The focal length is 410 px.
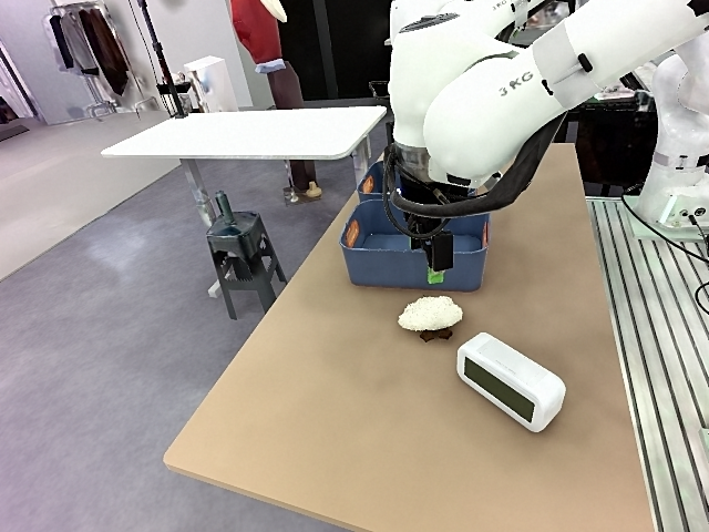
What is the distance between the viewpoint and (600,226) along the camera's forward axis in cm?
113.1

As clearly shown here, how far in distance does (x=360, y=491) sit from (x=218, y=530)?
111.7 centimetres

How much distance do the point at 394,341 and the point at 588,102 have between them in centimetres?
188.3

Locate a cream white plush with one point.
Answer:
(427,313)

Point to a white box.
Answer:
(538, 396)

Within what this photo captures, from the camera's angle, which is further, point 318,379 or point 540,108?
point 318,379

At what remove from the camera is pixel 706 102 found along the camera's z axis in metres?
0.870

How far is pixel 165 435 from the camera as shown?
1.647 meters

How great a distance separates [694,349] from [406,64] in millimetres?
757

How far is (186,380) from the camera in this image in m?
1.865

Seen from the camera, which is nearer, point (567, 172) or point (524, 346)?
point (524, 346)

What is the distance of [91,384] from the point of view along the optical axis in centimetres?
192.6

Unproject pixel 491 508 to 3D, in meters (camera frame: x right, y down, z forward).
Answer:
(0.154, 0.273, 0.460)

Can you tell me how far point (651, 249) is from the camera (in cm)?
101.9

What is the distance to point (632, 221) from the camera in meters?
1.109

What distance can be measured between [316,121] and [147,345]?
4.613 ft

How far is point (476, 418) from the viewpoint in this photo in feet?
1.809

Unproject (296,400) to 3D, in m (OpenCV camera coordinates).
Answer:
(-0.087, 0.202, 0.613)

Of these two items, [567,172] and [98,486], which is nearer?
[567,172]
